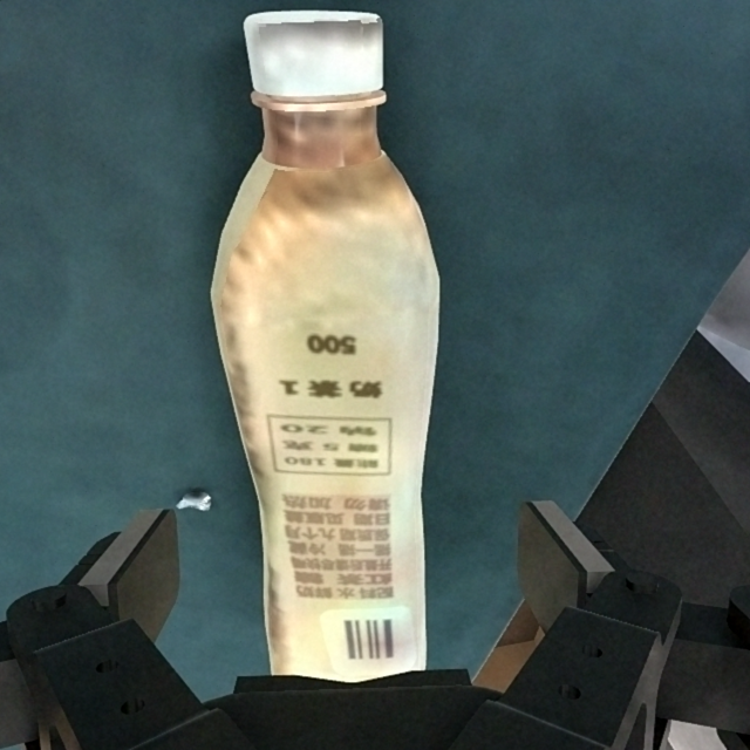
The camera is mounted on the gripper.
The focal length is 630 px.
depth reading for the spot at [380, 468] (centimeters):
17.5
hand lateral shift for the spot at [380, 468] (centimeters; positive means left):
-0.9
fingertip centering move for the spot at [336, 362] (centimeters; count left and up as positive):
(+0.3, +4.1)
the spot at [361, 202] horizontal offset from tool tip (centimeters; count left as positive):
-0.3
the spot at [361, 202] along-axis offset from the fingertips (centimeters):
0.5
fingers to the spot at [336, 362] forward along the gripper's axis (centimeters):
1.0
